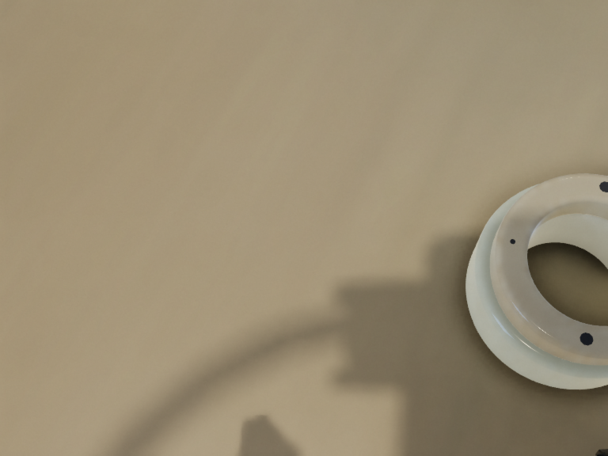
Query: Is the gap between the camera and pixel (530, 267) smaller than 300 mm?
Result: Yes.
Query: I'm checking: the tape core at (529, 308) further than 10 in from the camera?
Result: No.
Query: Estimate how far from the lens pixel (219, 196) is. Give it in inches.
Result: Roughly 7.1 in.
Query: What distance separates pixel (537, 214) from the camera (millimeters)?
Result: The camera is 143 mm from pixel (537, 214).
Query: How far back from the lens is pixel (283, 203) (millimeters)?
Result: Looks like 177 mm.
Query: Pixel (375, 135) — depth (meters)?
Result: 0.183 m or so.
